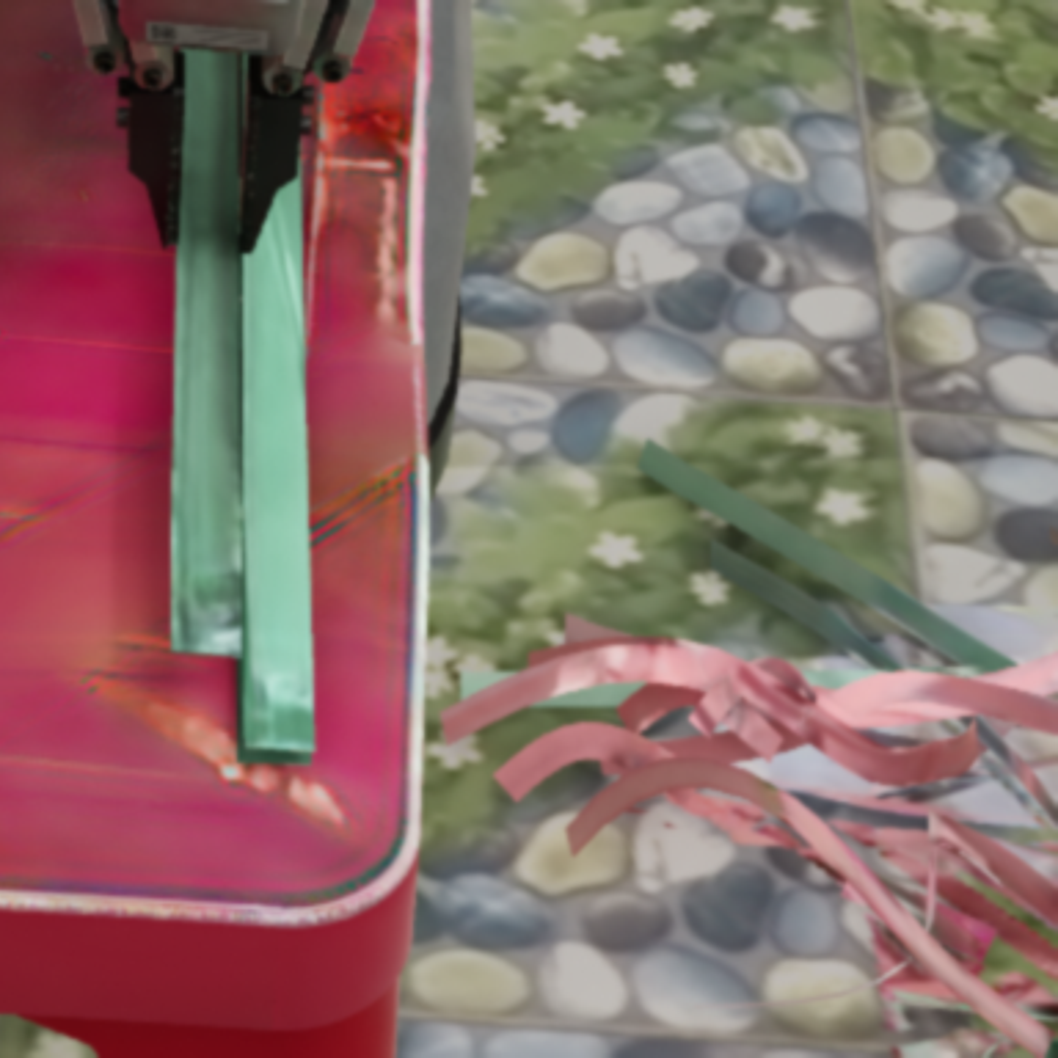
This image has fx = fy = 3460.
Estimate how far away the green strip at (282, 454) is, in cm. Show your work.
Actual span ≈ 1.7 cm
Opposite edges: (243, 455), (305, 454)
Span in the image = √((305 − 243)² + (455 − 454)²) = 62 px
Depth = focal length × actual span / span in the image = 3460 × 1.7 / 62 = 94.9 cm
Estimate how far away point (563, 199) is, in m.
1.805
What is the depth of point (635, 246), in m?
1.781
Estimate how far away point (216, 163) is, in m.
0.955
